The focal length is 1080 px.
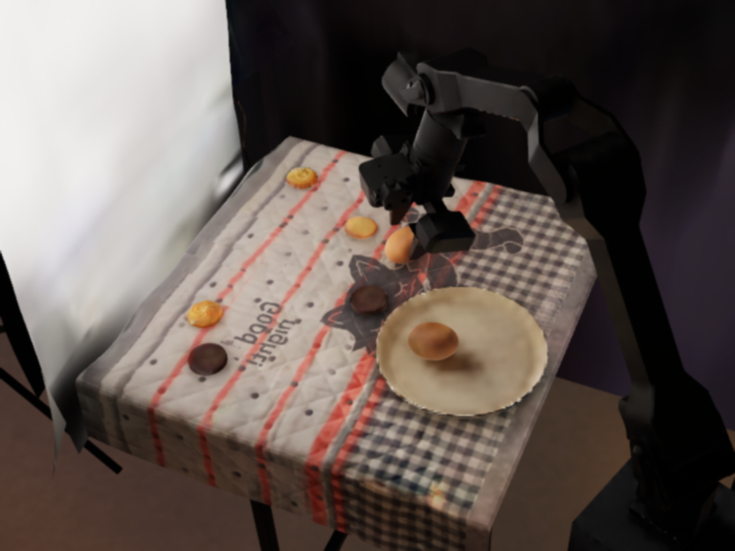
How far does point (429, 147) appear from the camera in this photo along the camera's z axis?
1.219m

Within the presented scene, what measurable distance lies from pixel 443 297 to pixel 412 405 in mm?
171

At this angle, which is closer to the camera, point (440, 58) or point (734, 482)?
point (440, 58)

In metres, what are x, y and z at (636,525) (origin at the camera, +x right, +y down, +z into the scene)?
(0.272, 0.253, 1.086)

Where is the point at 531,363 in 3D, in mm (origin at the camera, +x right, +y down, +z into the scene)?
(187, 101, 1227)

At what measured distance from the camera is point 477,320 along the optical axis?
1.282m

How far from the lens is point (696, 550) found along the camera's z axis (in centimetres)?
106.4

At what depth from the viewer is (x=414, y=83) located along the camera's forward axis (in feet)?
3.810

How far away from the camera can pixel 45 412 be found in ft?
6.590

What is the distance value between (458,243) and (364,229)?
0.643ft

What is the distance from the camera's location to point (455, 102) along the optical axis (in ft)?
3.708

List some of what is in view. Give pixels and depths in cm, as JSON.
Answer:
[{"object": "dark brown round cookie", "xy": [376, 298], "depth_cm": 130.9}, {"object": "plain yellow round cookie", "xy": [366, 230], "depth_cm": 139.8}, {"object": "swirled golden cookie", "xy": [210, 313], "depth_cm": 130.3}, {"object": "brown egg", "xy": [435, 336], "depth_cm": 121.4}]

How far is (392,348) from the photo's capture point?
1.254m

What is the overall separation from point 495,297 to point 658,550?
35.7 centimetres

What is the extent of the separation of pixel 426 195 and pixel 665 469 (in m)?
0.431

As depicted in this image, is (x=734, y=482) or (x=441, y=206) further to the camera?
(x=734, y=482)

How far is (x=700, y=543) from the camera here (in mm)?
1069

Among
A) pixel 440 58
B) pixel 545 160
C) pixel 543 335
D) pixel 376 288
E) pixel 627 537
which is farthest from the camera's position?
pixel 376 288
